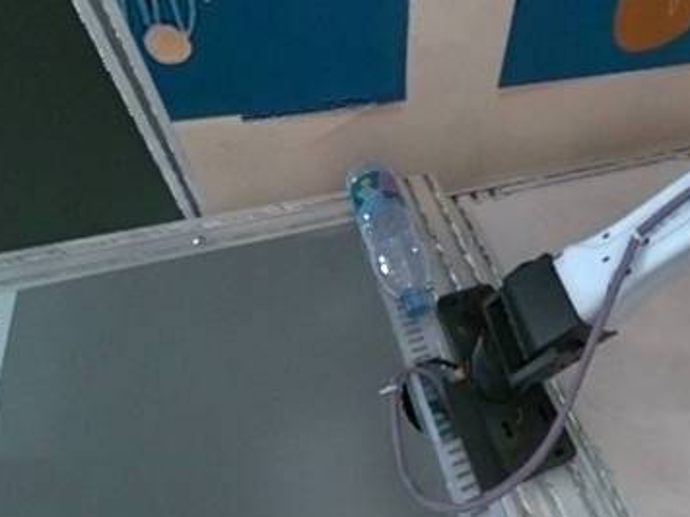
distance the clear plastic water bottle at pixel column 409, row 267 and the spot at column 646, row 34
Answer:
45.8 cm.
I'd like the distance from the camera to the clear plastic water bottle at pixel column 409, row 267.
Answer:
47.4 cm.
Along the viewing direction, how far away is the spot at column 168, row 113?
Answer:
51.2 cm.
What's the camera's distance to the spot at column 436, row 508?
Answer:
32.7 cm.
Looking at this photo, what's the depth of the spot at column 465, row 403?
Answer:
42.7 cm.
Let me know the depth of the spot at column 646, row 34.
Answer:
51.2 cm.
